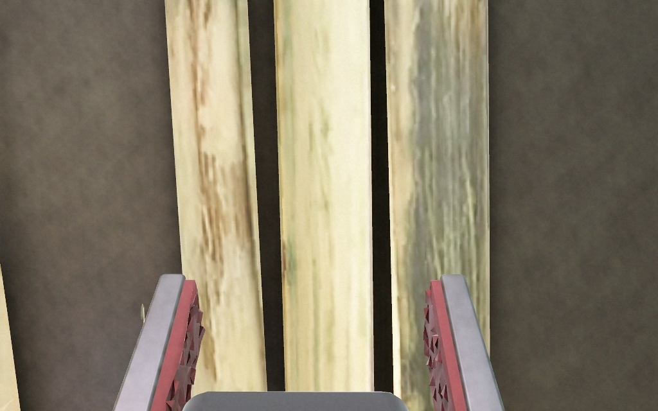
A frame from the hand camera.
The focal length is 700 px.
How far do the fingertips need to slide left or right to match up with the split bamboo located at (330, 151) (centimetres)? right 0.4
Identify whether pixel (651, 338) is left or right of the gripper in the image. right
What side-to-side motion aligns the claw with pixel (300, 113) (centimetres)? left 0.7
Find the left/right offset of pixel (630, 71) relative to the tips of the gripper. I need it in centimetres. right 12.8
If the hand keeps moving straight where it points, how far until the fingertips are level with the split bamboo located at (330, 151) (centimetres)? Leave out the unit. 11.6
